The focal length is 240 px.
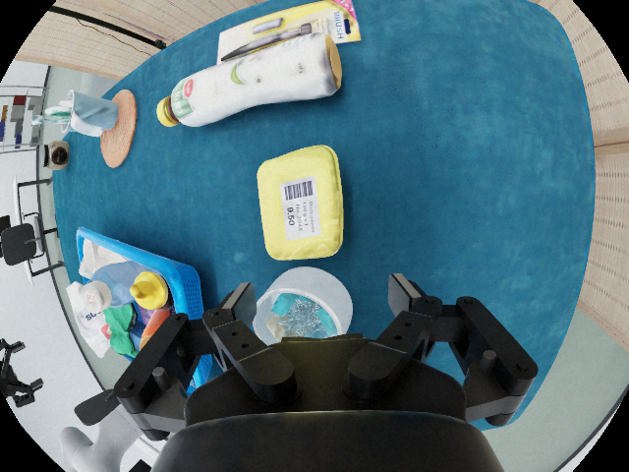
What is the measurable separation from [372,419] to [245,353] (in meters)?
0.054

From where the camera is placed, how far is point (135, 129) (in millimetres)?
313

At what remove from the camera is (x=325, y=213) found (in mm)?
197

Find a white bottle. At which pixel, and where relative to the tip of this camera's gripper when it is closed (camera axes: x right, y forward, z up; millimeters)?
(229, 88), offset (-88, 43, 179)

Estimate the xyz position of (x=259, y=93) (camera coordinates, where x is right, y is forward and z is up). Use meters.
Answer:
(-0.052, 0.200, 0.136)

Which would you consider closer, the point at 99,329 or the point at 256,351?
the point at 256,351

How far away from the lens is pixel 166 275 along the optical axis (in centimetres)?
24.2

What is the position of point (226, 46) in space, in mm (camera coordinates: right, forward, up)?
(-119, 240, 256)

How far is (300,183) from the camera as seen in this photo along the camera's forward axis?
19.7 centimetres

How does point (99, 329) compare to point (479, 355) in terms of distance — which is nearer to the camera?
point (479, 355)

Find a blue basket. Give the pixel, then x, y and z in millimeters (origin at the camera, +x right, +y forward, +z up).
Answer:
(174, 272), at (-162, 243, -43)

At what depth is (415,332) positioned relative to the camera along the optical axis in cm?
7.1

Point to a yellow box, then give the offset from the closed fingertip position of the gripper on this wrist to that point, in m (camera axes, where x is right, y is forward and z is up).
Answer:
[291,180], offset (-0.024, 0.046, 0.081)

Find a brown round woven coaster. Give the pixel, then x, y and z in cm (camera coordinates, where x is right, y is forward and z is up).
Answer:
(112, 147), at (-39.7, 33.4, 17.3)

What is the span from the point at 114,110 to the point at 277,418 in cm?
53.3

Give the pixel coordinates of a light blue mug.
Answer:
[85,113]

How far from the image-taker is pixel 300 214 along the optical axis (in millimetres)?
204

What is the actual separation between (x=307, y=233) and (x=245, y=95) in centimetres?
14.9

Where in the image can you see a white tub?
[306,275]

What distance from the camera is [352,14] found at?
194mm

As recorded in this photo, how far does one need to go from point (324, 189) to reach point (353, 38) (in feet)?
0.607

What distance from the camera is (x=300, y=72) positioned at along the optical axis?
17.5cm

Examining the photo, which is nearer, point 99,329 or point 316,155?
point 316,155
